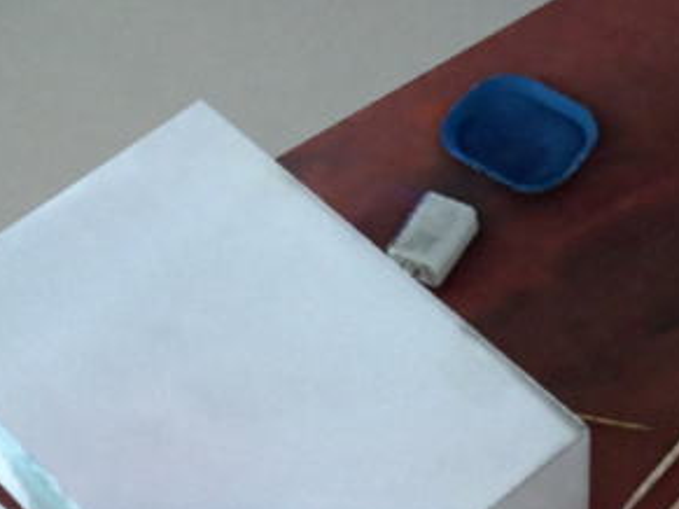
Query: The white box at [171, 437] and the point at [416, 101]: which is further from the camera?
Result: point at [416, 101]
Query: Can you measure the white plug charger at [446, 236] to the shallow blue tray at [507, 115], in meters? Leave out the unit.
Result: 0.12
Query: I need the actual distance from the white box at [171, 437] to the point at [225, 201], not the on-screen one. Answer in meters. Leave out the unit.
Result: 0.17
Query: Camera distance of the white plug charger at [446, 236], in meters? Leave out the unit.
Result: 1.61
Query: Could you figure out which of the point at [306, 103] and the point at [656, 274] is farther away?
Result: point at [306, 103]
